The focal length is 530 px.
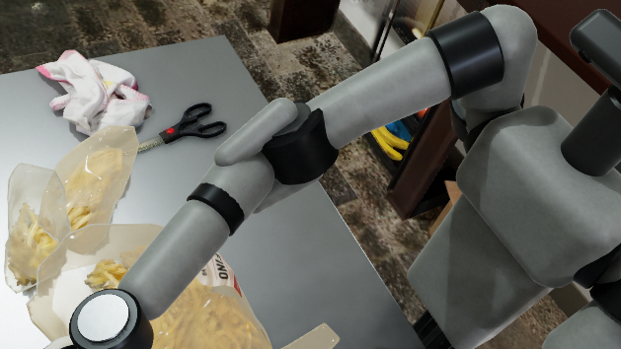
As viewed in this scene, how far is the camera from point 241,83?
1186 mm

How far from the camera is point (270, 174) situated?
596mm

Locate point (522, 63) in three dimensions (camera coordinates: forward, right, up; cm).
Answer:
(60.2, 23.9, 12.5)

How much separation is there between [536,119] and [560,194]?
0.105m

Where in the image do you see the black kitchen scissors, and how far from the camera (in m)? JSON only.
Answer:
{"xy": [173, 133], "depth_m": 1.045}

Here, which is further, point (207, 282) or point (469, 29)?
point (207, 282)

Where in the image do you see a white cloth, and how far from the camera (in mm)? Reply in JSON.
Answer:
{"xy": [96, 86], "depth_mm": 1005}

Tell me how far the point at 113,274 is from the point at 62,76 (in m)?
0.462

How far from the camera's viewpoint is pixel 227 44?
1259 mm

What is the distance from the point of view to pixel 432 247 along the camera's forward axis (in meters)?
0.840

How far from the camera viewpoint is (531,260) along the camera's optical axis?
62.7cm

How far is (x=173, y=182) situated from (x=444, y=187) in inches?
54.44

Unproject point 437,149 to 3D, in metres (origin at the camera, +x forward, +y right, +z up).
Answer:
(1.810, 0.434, 0.085)

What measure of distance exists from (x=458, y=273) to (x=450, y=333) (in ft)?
0.417

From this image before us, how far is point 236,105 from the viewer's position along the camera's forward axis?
1139 millimetres

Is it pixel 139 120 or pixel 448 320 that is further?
pixel 139 120

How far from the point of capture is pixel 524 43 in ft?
1.924

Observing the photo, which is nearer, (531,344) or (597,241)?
(597,241)

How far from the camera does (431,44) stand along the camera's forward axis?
60.2 centimetres
